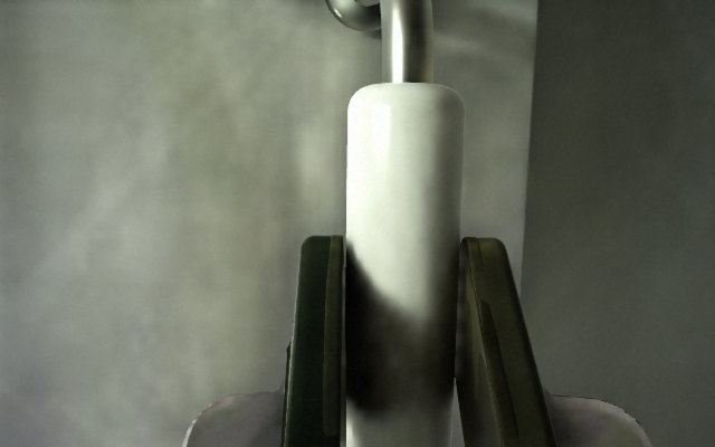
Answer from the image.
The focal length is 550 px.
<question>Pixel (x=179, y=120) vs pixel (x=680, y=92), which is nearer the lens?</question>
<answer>The nearer one is pixel (x=179, y=120).</answer>
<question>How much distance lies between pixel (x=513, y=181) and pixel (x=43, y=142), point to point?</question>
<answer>Close to 9.1 cm.</answer>
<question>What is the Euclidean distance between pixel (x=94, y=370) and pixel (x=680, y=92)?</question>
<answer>Close to 21.0 cm.</answer>
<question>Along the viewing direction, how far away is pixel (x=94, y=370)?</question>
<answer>Depth: 9.8 cm.</answer>
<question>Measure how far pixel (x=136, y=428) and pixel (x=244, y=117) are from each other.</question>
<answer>approx 6.0 cm</answer>
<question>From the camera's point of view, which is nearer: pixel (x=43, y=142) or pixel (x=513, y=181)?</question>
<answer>The nearer one is pixel (x=43, y=142).</answer>
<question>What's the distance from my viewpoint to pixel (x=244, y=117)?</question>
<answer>Pixel (x=244, y=117) sits about 10.0 cm away.</answer>
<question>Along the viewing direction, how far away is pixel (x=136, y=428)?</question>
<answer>That's 10.2 cm.</answer>
